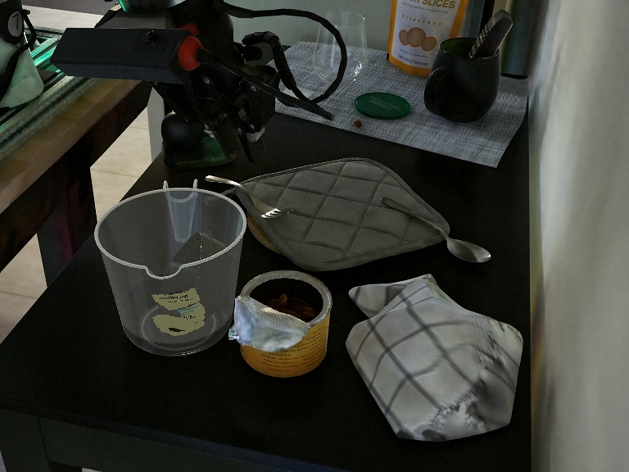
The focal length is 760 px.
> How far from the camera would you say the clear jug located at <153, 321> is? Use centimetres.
68.1
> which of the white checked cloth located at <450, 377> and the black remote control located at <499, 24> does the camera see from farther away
black remote control
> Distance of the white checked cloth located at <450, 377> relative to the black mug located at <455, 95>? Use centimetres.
56.6
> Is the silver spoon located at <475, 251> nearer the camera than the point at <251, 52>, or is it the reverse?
point at <251, 52>
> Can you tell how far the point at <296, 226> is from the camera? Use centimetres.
87.3
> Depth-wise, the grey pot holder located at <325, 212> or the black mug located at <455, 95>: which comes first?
grey pot holder
